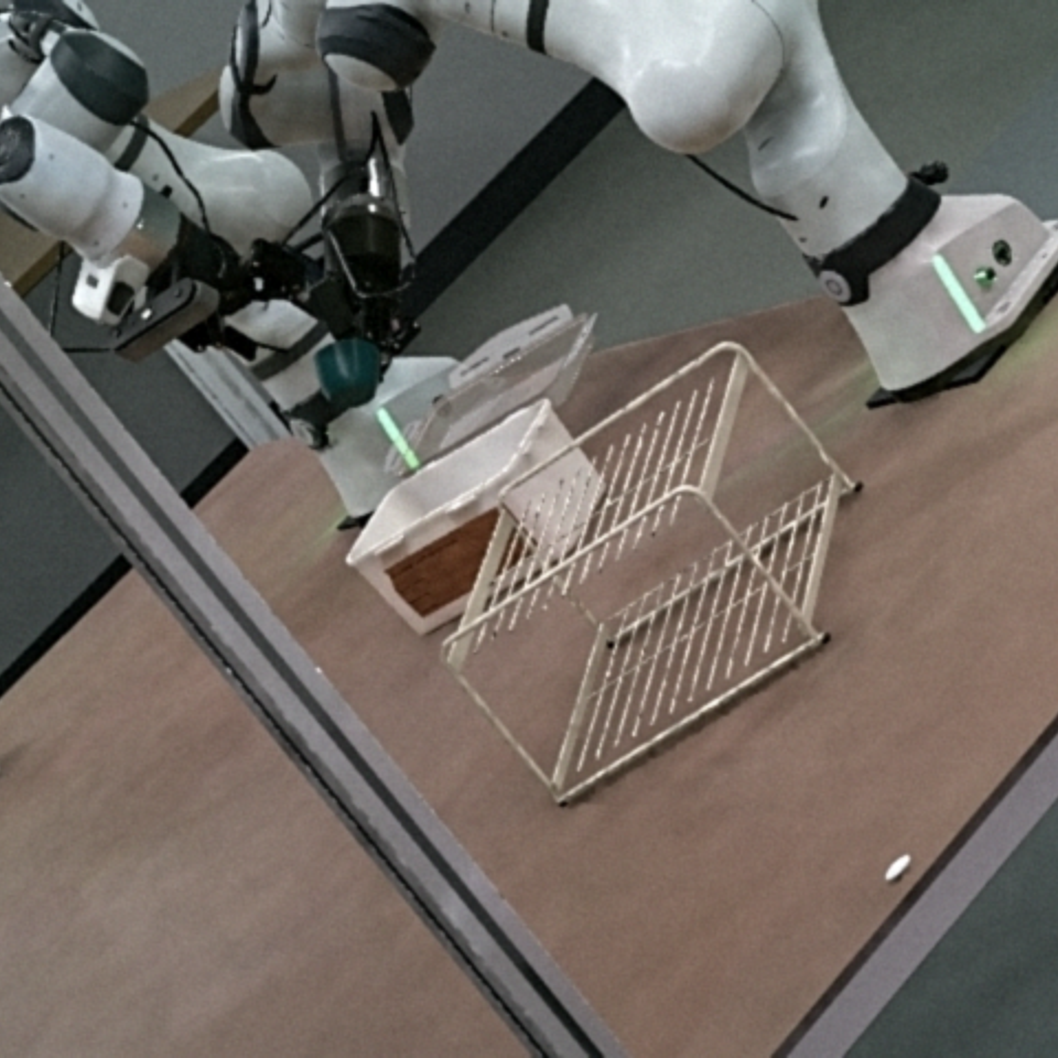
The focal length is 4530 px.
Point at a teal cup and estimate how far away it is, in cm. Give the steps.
Position in the image: (351, 366)
Edges: (346, 339), (346, 407)
Span in pixels = 407 - 339 = 68 px
Actual span ~ 6.7 cm
Distance from the camera = focal length * actual span / span in pixels = 4530 * 6.7 / 68 = 446.3 cm
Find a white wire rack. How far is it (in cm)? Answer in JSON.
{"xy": [816, 569], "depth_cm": 371.4}
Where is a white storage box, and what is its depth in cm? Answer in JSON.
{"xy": [463, 437], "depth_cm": 443.0}
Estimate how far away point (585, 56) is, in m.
3.89
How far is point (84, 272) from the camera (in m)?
4.17
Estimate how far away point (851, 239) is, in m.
3.91
